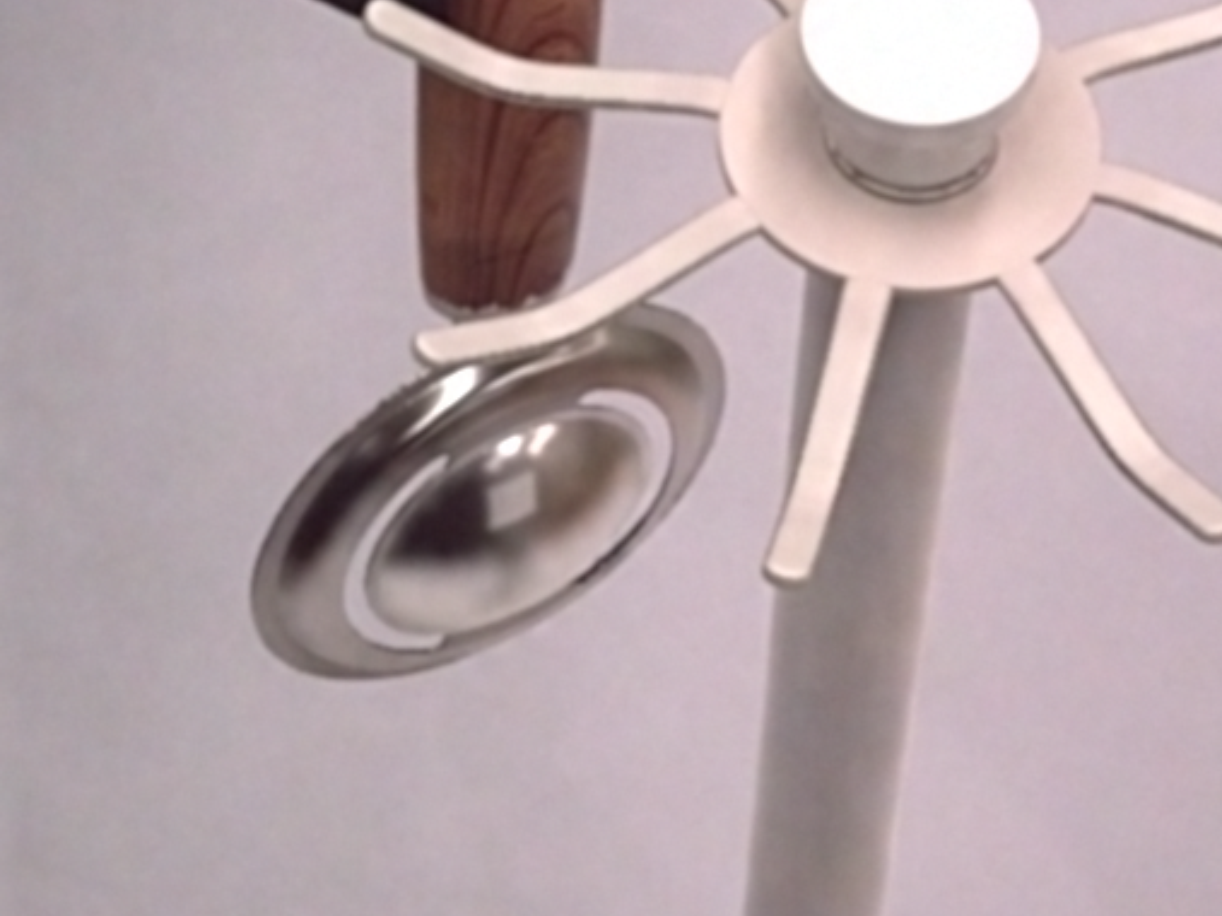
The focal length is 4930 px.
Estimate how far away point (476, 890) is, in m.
0.93
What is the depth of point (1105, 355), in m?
1.02
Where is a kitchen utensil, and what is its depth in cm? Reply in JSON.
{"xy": [466, 526], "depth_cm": 65.7}
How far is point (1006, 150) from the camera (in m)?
0.52
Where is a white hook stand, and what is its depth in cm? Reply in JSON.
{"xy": [941, 181], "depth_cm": 50.9}
